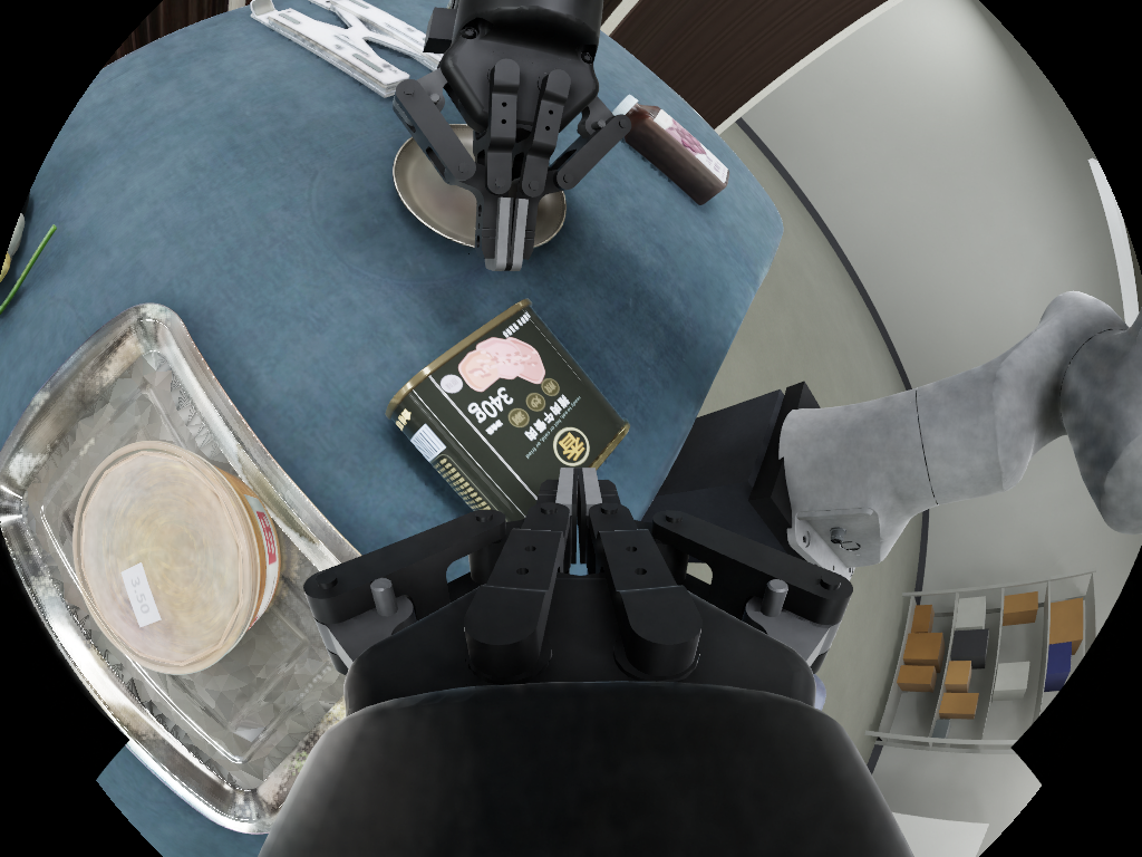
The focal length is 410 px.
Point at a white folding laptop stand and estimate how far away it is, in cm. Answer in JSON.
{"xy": [347, 51], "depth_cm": 21.5}
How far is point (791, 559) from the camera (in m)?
0.086
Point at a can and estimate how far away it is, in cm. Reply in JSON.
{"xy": [510, 371], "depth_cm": 19.2}
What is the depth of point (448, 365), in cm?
17.7
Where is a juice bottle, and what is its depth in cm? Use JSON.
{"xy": [675, 163], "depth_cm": 39.0}
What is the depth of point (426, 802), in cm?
1.7
